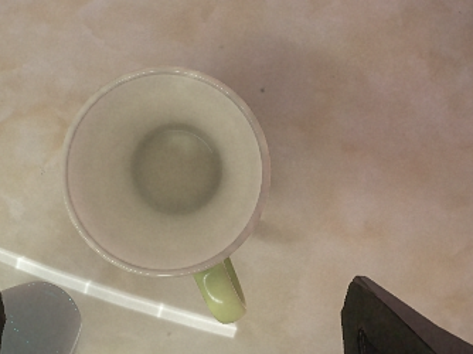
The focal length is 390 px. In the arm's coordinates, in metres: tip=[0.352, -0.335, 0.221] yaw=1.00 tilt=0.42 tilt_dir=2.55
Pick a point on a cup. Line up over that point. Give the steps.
Cup: pixel (177, 147)
Going straight down, the gripper lands at: (183, 226)
Error right in the picture ≈ -0.004 m
Error up in the picture ≈ 0.046 m
Picture right, in the arm's axes = (cos(yaw), sin(yaw)) = (cos(1.00), sin(1.00)) = (0.540, 0.841)
Picture up, in the arm's axes = (-sin(yaw), cos(yaw)) = (-0.841, 0.540)
Move = error right × picture right + error up × picture up = -0.004 × (0.540, 0.841) + 0.046 × (-0.841, 0.540) = (-0.041, 0.021) m
Goal = tip + move = (0.352, -0.335) + (-0.041, 0.021) = (0.311, -0.314) m
Distance to move = √((-0.041)² + 0.021²) = 0.046 m
Already lined up (within 0.02 m)? 0.046 ≥ 0.02, so no
